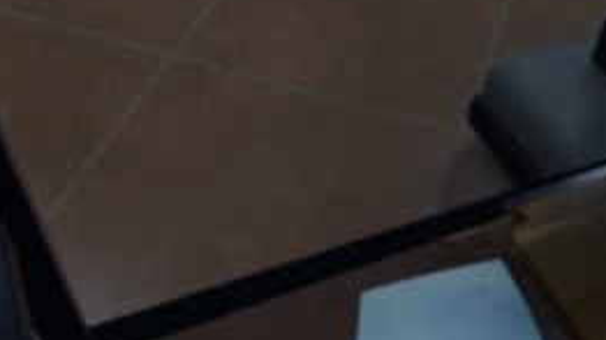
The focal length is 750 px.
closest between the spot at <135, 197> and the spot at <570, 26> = The spot at <135, 197>.
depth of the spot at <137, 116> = 1.43 m.
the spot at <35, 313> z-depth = 0.47 m.
